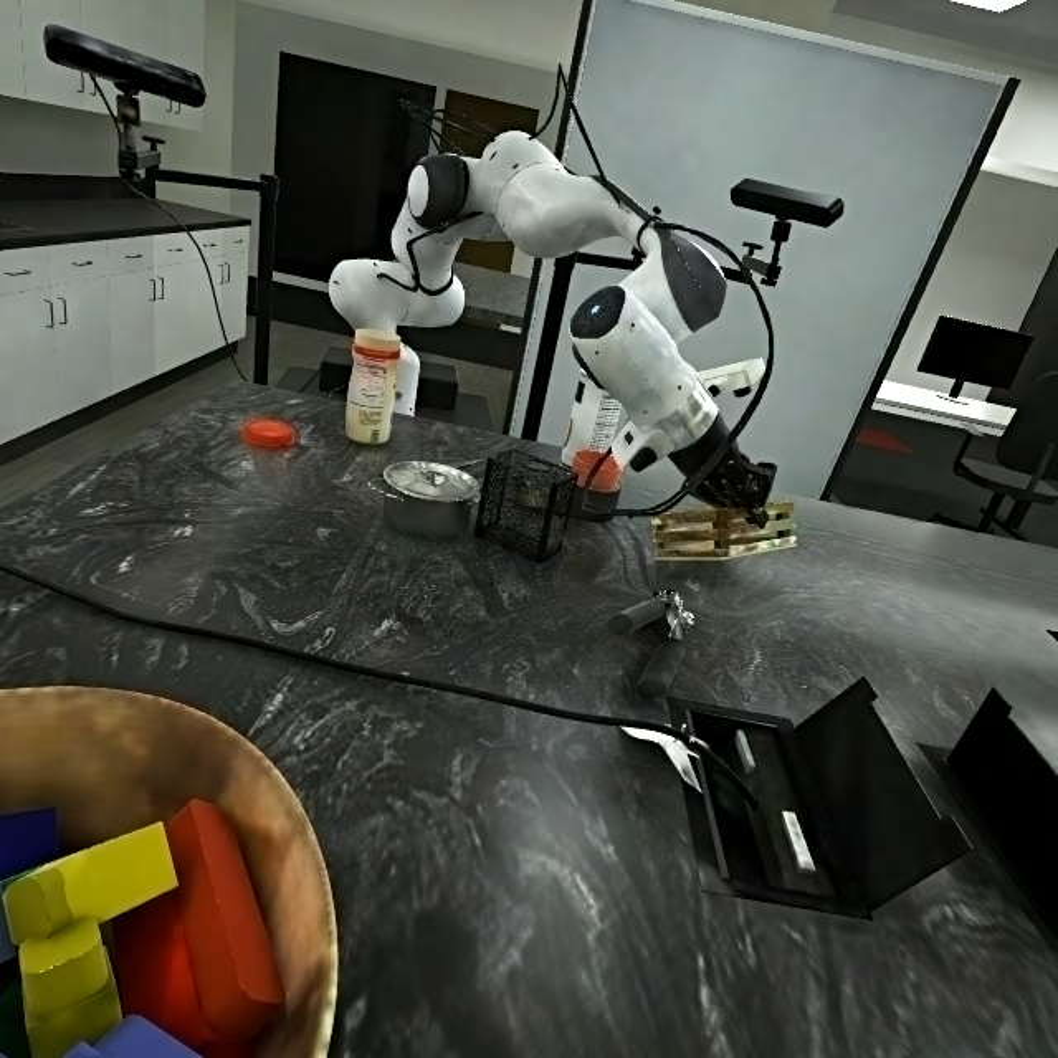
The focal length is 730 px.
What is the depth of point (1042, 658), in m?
0.95
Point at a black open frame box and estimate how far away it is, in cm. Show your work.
Pixel: (506, 455)
Endpoints: (512, 551), (536, 456)
Size in the image = sqrt((536 - 512)**2 + (551 - 456)**2) = 98 px
Real size ~ 12.5 cm
Depth = focal length * real size / size in the image = 730 * 12.5 / 98 = 93.1 cm
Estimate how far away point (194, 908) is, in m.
0.35
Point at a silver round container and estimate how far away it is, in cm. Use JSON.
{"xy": [432, 524], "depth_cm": 91.3}
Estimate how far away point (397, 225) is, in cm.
121.8
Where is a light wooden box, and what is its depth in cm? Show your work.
Pixel: (718, 548)
Endpoints: (653, 539), (794, 527)
Size in the image = sqrt((794 - 653)**2 + (539 - 527)**2) = 142 px
Real size ~ 18.7 cm
Depth = focal length * real size / size in the image = 730 * 18.7 / 142 = 96.1 cm
